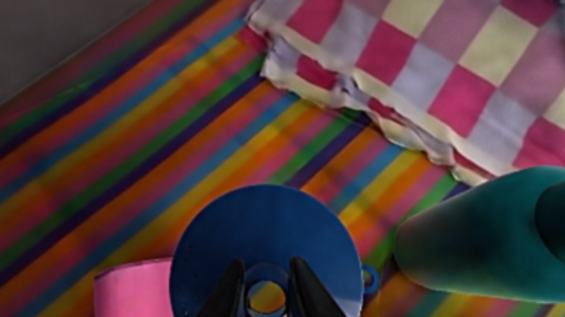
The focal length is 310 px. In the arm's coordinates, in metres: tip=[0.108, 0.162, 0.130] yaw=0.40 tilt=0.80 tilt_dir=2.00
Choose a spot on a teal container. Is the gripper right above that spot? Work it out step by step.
Teal container: pixel (478, 258)
Spot straight below the gripper: (270, 274)
Error right in the picture: about 0.155 m
Error up in the picture: about 0.007 m
Picture right, in the arm's axes = (cos(yaw), sin(yaw)) = (cos(0.40), sin(0.40)) = (0.921, 0.389)
Picture up, in the arm's axes = (-sin(yaw), cos(yaw)) = (-0.389, 0.921)
Move = error right * picture right + error up * picture up = 0.155 * (0.921, 0.389) + 0.007 * (-0.389, 0.921) = (0.140, 0.067) m
Target = tip + move = (0.108, 0.162) + (0.140, 0.067) = (0.248, 0.229) m
Length of the move = sqrt(0.140^2 + 0.067^2) = 0.155 m
Lined up (within 0.02 m)? 0.155 >= 0.02, so no
